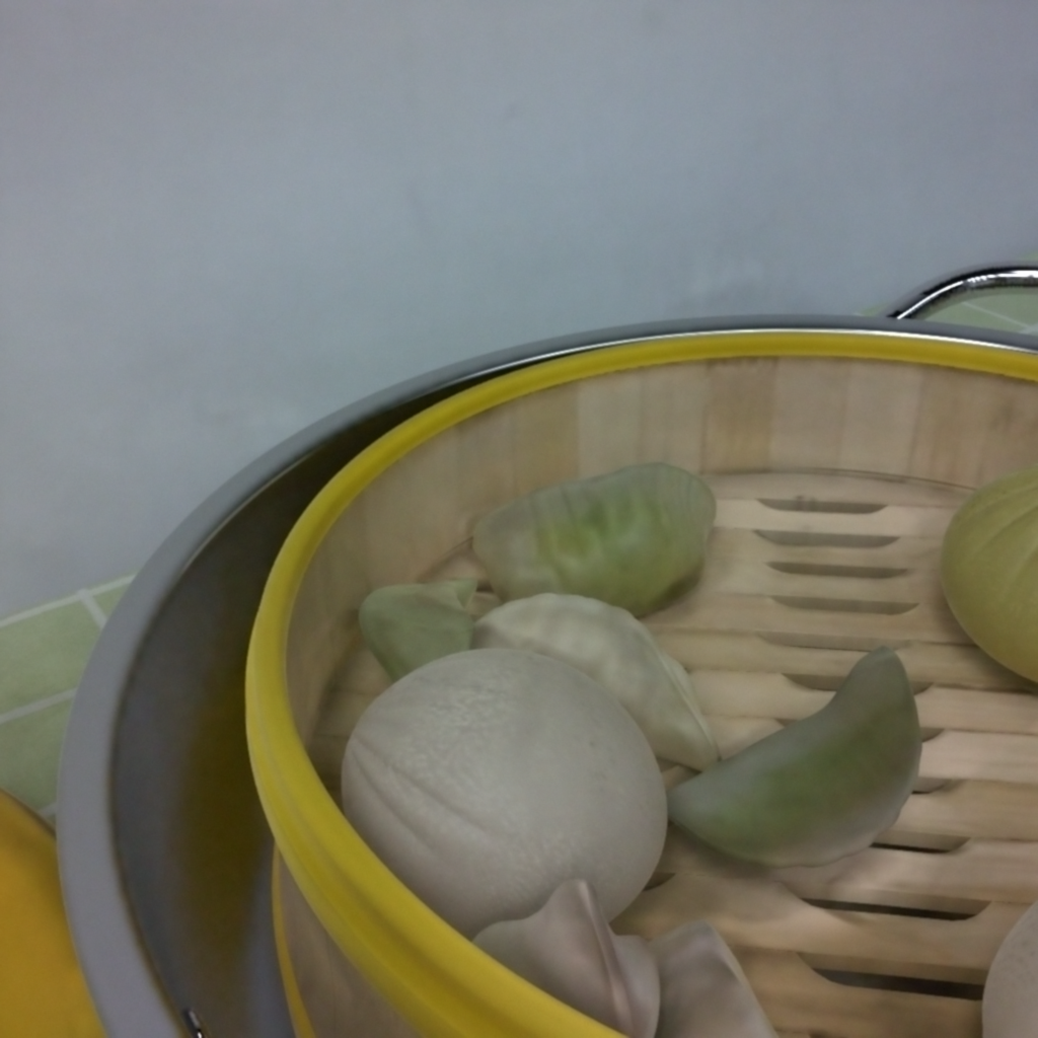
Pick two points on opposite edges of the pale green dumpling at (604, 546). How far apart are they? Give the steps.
True size ≈ 5.4 cm
Edges: (486, 574), (713, 521)
Size in the image = √((713 - 486)² + (574 - 521)²) = 233 px
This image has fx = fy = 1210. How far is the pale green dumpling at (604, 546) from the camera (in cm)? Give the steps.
Depth = focal length · true size / size in the image = 1210 · 5.4 / 233 = 28.0 cm
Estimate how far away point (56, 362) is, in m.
0.334
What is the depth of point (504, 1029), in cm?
13.6
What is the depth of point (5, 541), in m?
0.347
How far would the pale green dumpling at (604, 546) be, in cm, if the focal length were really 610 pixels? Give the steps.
Depth = focal length · true size / size in the image = 610 · 5.4 / 233 = 14.1 cm
